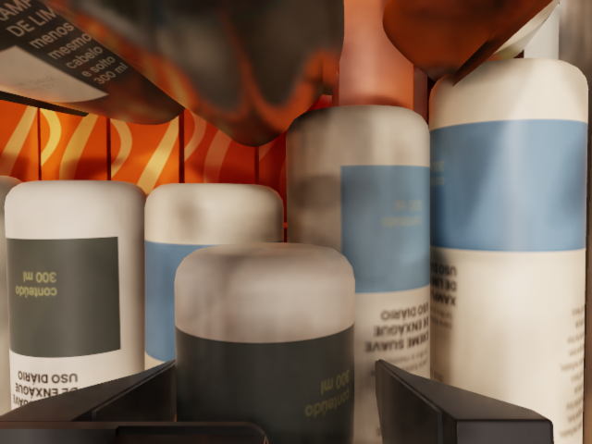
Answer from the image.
Question: Which is more close to camera, the spot at column 373, row 268 or the spot at column 185, row 17?
Answer: The spot at column 185, row 17

Question: At what distance from the camera does the spot at column 517, row 368 appear?
Answer: 0.182 metres

Question: So how far is the spot at column 479, row 162 from the spot at column 517, row 368?
Answer: 0.074 metres

Question: Measure the spot at column 185, row 17 to the spot at column 55, row 359, straight line.
Answer: 0.157 metres

